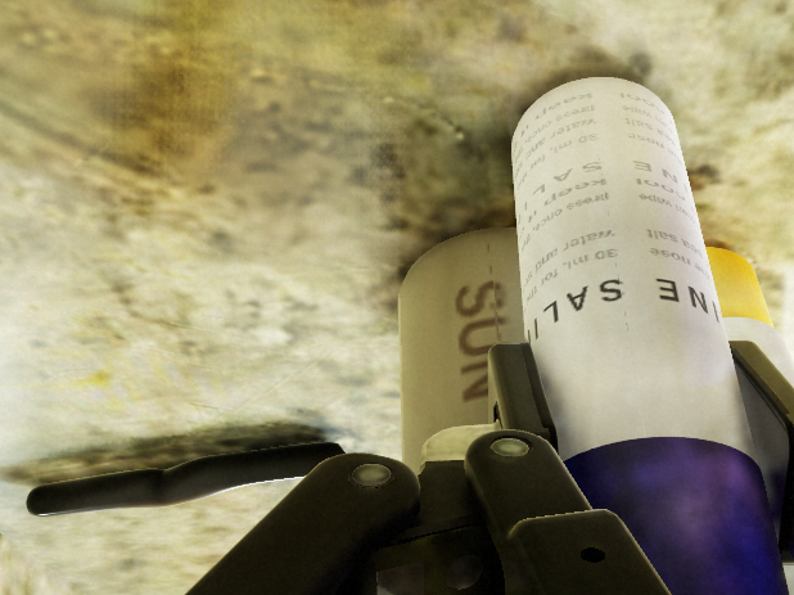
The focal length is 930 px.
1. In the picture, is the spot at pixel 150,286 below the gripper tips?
no
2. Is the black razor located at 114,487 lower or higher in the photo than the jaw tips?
lower
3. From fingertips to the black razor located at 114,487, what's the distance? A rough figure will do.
0.20m
